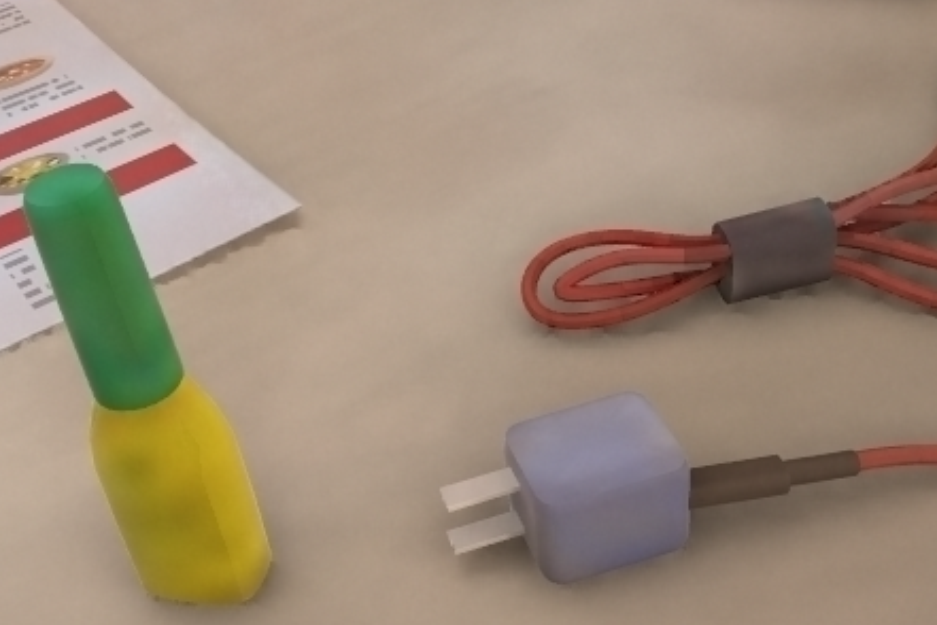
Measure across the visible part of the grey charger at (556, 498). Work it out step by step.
Actual size ~ 5.3 cm
Endpoints: (446, 533), (686, 459)
Size in the image = sqrt((686 - 446)**2 + (533 - 459)**2) = 251 px
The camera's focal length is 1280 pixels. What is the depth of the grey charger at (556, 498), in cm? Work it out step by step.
Depth = focal length * actual size / size in the image = 1280 * 5.3 / 251 = 27.0 cm
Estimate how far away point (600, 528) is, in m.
0.257
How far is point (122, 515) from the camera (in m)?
0.264
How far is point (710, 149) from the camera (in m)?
0.385
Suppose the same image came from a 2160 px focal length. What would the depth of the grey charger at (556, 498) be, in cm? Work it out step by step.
Depth = focal length * actual size / size in the image = 2160 * 5.3 / 251 = 45.6 cm
